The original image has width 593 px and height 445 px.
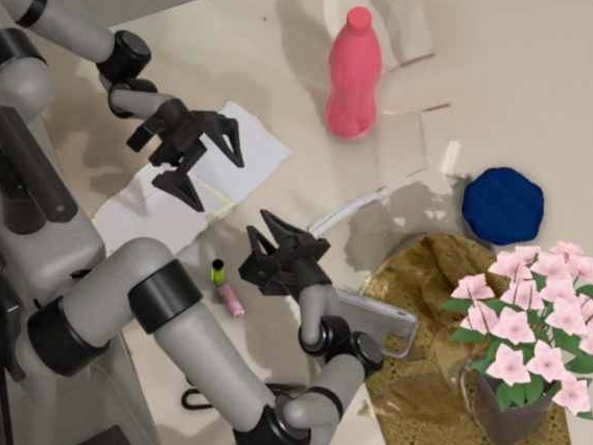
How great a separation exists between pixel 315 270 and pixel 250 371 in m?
0.348

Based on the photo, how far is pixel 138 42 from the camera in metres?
4.496

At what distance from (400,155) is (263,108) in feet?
0.711

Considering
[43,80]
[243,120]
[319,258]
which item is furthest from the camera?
[243,120]

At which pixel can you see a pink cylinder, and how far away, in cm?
(235, 309), 456.5 cm

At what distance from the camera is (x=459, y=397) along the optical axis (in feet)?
14.857

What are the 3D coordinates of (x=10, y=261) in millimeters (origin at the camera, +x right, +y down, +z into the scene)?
(-369, 51, 4111)

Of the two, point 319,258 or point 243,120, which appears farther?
point 243,120

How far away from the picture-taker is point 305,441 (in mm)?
4062

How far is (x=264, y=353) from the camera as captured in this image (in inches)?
179.26

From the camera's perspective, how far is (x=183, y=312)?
4.011m

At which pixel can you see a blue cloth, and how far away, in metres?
[496, 221], 4.633 metres

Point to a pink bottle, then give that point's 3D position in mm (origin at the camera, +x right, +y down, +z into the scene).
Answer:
(350, 91), at (77, -188, 4580)

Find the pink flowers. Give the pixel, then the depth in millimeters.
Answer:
[526, 345], 4263 millimeters

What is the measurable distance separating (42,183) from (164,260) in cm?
18.6

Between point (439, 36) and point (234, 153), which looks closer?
point (234, 153)

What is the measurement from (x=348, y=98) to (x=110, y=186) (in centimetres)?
37.6

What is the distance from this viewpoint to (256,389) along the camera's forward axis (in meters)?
4.037

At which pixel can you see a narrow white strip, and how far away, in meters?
(341, 212), 4.662 meters

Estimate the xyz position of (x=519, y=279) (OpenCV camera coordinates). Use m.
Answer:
(0.291, 0.074, 4.157)

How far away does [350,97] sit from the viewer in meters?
4.600

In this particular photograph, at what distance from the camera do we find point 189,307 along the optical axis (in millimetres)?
4012
